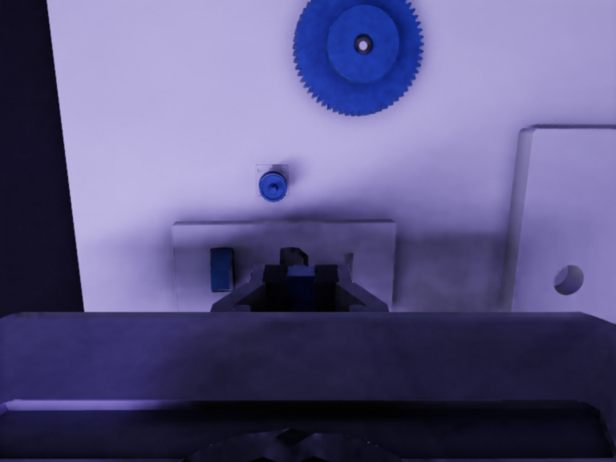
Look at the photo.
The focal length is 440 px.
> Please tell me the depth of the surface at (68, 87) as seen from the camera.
around 209 mm
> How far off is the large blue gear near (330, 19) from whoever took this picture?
around 202 mm
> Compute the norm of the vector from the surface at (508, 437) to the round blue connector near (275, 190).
around 129 mm
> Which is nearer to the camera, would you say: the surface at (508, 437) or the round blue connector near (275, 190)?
the surface at (508, 437)
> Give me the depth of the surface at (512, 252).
around 238 mm
